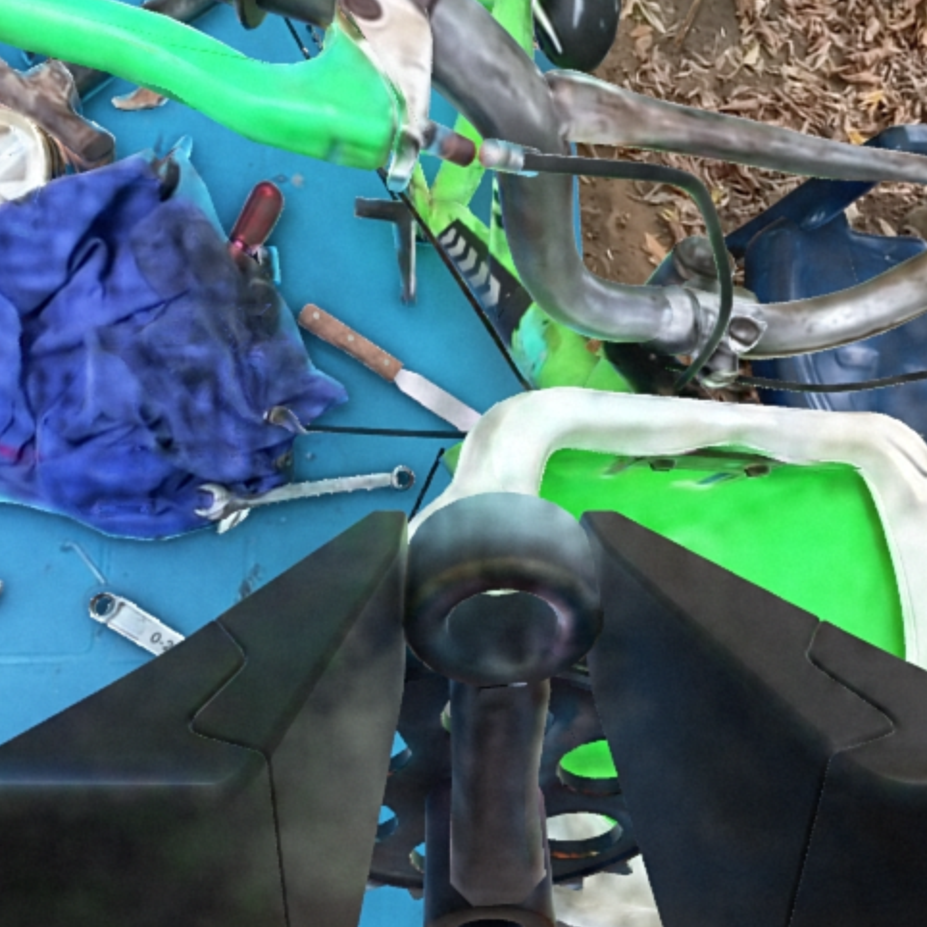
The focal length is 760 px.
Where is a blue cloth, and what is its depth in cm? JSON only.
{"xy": [147, 372], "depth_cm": 47.9}
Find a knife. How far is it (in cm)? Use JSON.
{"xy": [316, 320], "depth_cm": 58.2}
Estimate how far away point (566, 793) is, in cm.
14.3
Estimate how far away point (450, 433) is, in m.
0.430
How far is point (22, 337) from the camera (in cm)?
47.7
